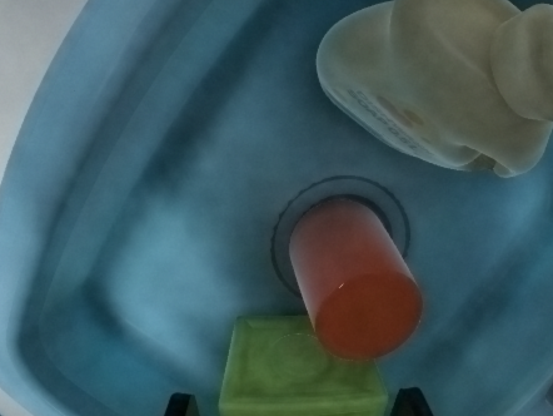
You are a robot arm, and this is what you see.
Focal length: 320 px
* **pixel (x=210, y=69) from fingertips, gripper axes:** 30 mm to the left / 110 mm up / 33 mm forward
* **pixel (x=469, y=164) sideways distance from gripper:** 52 mm to the right
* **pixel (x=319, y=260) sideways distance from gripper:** 6 mm to the right
